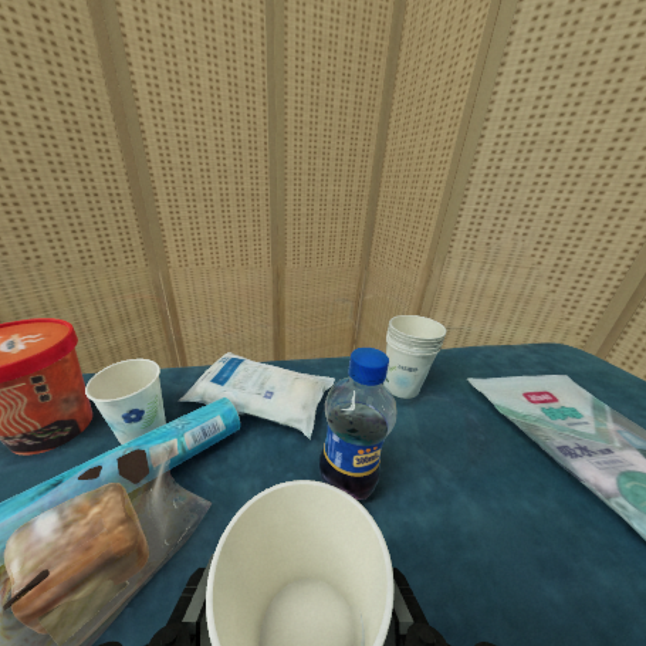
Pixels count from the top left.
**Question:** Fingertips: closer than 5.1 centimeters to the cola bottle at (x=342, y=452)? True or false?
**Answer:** false

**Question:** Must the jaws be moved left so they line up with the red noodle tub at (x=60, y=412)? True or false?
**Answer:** true

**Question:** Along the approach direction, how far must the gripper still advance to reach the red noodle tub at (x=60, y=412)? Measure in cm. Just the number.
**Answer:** 17.4

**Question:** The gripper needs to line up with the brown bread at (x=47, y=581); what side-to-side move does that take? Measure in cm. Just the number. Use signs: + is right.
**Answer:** -14.4

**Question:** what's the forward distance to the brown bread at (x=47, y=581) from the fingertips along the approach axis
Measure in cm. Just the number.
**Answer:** 2.8

